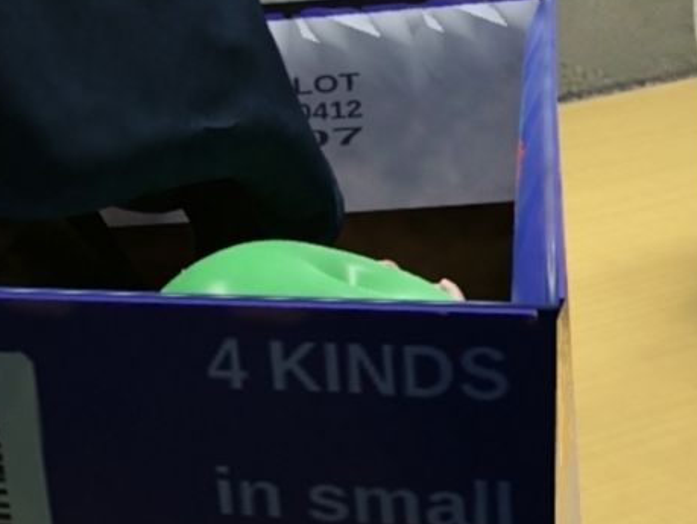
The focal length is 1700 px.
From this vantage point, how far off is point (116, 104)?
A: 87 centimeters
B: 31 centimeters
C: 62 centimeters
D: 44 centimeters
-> B
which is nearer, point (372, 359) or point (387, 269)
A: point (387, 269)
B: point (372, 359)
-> B
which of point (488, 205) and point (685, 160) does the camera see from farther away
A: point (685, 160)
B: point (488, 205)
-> A
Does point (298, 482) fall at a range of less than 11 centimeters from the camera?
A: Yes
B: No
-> B
